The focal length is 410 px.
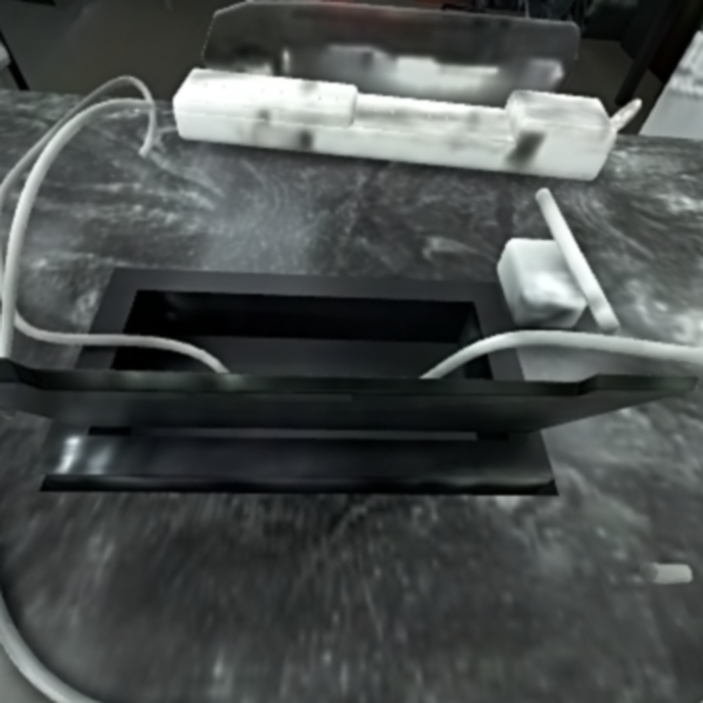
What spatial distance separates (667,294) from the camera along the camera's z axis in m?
0.262

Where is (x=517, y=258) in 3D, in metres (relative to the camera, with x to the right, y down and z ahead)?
(0.088, -0.042, 0.238)

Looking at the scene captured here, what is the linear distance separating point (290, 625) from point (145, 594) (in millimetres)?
52

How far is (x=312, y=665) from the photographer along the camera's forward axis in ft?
0.371

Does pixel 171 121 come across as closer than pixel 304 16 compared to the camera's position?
Yes

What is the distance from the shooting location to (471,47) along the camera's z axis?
2.134 ft

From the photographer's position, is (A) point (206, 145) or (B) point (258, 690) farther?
(A) point (206, 145)

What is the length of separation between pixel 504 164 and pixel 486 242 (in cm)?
8.8

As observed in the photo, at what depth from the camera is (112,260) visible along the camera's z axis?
24.7 centimetres

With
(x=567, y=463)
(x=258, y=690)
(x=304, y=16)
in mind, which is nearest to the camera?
(x=258, y=690)

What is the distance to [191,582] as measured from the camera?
12.9 cm

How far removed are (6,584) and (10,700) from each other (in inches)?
1.45

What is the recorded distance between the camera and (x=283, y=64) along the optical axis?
25.84 inches

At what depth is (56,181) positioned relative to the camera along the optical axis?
297 mm

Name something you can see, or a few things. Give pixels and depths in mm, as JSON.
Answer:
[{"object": "white power strip", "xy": [436, 131], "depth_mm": 333}]

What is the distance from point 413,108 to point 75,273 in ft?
0.862

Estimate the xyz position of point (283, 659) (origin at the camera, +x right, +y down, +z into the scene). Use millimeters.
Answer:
(-23, 102, 114)

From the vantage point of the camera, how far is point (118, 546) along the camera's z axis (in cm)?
13.6
